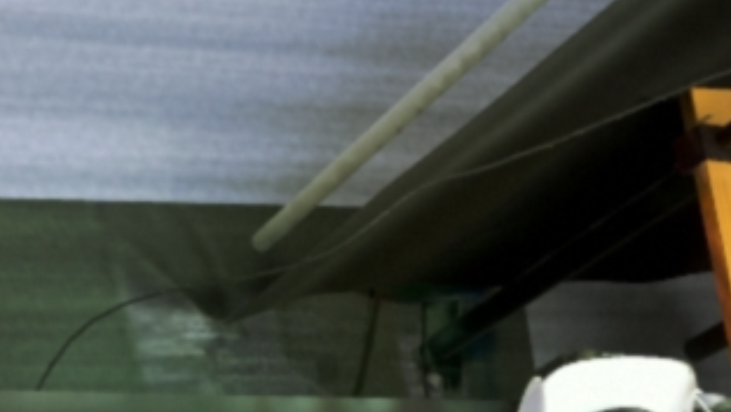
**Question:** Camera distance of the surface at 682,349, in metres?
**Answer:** 3.38 m

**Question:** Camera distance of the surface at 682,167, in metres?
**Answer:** 2.46 m

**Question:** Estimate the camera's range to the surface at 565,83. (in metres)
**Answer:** 2.43 m

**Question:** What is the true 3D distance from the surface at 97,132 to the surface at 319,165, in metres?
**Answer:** 0.35 m

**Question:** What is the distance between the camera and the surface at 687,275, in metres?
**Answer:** 3.43 m

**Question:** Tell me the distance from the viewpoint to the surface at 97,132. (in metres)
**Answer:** 3.09 m

